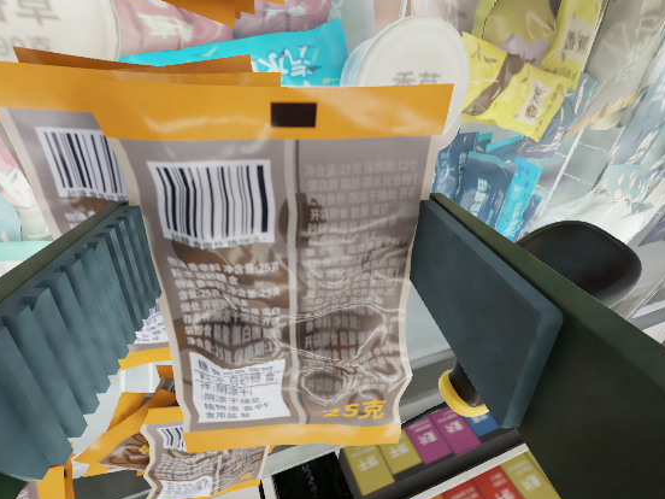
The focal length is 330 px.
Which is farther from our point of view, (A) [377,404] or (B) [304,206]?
(A) [377,404]

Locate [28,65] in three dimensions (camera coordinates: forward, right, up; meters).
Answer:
(0.078, -0.075, 0.045)

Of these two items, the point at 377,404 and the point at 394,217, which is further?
the point at 377,404

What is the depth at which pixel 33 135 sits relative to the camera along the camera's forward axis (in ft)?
0.277

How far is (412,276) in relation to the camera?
8.9 centimetres

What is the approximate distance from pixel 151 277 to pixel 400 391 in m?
0.081

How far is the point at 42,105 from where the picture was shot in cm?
8.2

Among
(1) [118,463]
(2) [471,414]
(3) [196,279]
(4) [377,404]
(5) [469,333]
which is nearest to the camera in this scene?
(5) [469,333]

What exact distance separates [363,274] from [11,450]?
0.227 ft

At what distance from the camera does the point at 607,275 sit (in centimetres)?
19.3

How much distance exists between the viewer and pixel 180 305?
87 mm

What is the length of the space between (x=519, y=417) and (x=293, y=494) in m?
0.798

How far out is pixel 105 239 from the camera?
0.062m

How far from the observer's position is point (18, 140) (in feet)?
0.275

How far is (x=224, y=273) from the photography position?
8.0cm

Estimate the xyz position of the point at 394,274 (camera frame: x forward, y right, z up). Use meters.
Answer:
(0.090, 0.016, -0.006)
